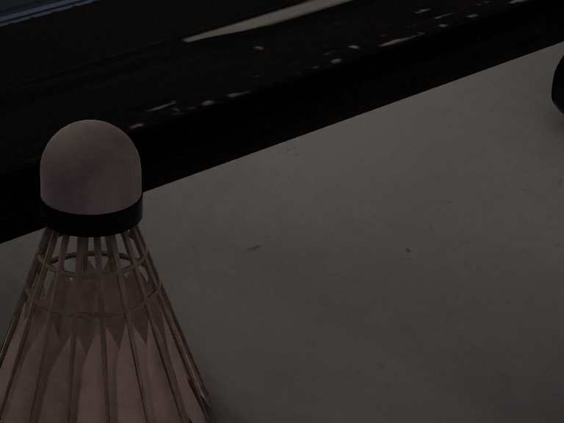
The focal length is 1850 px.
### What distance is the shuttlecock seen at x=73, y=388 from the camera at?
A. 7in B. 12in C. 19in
C

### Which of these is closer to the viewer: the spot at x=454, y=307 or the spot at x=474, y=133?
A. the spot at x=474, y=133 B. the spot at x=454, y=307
B

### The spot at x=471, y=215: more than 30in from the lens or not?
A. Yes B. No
B

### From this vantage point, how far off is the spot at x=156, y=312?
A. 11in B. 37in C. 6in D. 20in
D

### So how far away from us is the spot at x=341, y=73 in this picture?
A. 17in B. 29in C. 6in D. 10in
B

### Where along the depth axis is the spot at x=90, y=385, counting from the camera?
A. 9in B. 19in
B

